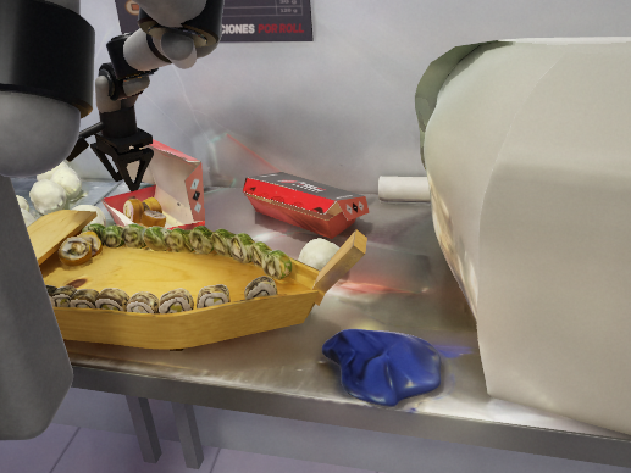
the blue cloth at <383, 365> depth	0.765 m
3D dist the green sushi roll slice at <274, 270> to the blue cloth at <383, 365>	0.222 m
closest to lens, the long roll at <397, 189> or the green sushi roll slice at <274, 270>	the green sushi roll slice
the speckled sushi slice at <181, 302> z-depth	0.821 m
